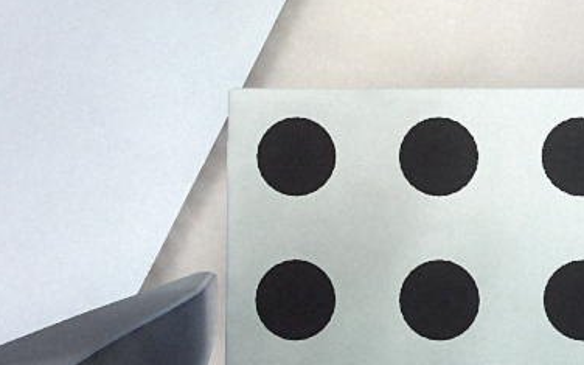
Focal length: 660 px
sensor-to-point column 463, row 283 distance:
85 millimeters
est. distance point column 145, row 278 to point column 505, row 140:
86 millimeters
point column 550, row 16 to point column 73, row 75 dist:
104 millimeters
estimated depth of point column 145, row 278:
143 millimeters
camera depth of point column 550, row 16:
141 millimeters
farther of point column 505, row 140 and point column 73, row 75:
point column 73, row 75
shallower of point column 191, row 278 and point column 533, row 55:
point column 191, row 278
